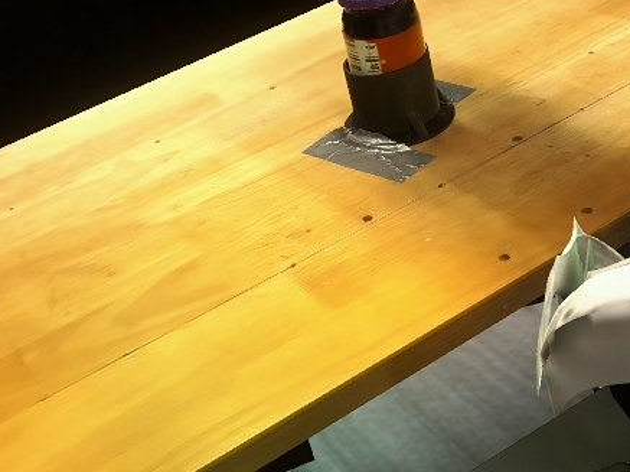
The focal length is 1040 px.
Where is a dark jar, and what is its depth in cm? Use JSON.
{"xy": [394, 31], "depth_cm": 90.2}
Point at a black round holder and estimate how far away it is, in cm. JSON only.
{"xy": [378, 143], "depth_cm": 94.5}
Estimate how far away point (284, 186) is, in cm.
92.6
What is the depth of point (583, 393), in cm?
182.1
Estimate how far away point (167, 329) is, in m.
0.78
